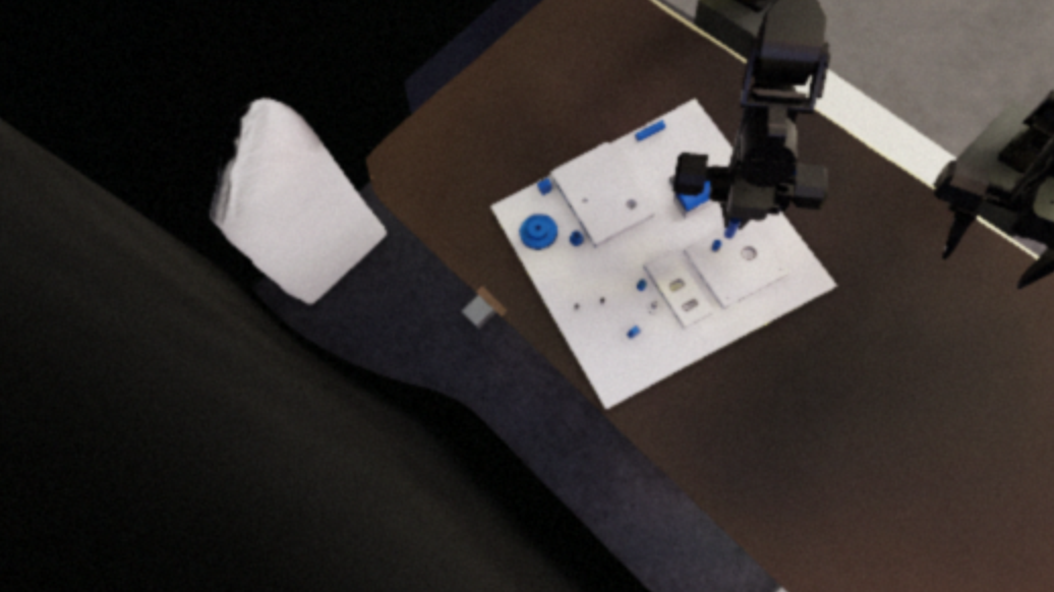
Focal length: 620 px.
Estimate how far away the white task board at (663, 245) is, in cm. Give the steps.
Real size ≈ 37.8 cm
Opposite edges: (606, 142), (720, 347)
Size in pixels = √((720 - 606)² + (347 - 142)²) = 235 px
Depth = focal length · real size / size in pixels = 620 · 37.8 / 235 = 99.7 cm
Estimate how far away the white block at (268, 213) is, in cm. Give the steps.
Real size ≈ 34.9 cm
Opposite edges: (235, 245), (331, 155)
Size in pixels = √((331 - 235)² + (245 - 155)²) = 132 px
Depth = focal length · real size / size in pixels = 620 · 34.9 / 132 = 163.9 cm
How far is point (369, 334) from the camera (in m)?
1.916
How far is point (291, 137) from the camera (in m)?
1.525
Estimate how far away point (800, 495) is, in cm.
83.2
